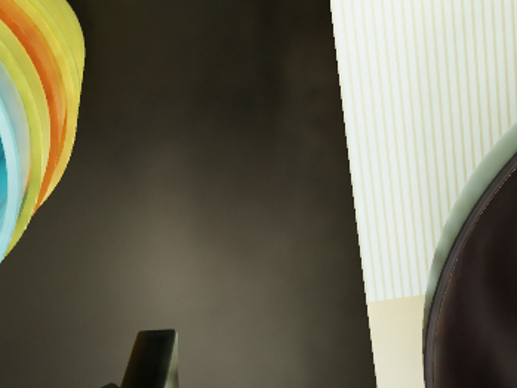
From the end effector fingertips to the yellow cup @ 8,40 it is 106 mm.
Right now, the spot at 276,240 is 159 mm from the gripper tips.
